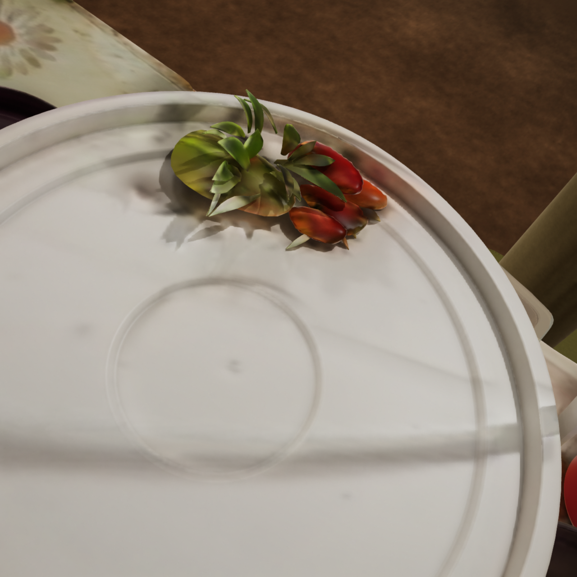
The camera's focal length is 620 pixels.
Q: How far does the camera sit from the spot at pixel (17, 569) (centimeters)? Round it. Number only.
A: 13
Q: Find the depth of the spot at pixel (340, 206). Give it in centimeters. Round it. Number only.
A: 19
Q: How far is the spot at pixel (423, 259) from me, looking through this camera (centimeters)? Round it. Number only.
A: 19
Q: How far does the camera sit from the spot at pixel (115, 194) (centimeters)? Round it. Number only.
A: 18
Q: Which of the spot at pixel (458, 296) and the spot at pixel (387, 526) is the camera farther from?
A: spot at pixel (458, 296)
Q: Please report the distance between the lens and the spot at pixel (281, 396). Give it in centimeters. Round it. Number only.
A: 16
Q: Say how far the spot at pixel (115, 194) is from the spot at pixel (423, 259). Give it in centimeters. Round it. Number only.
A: 9
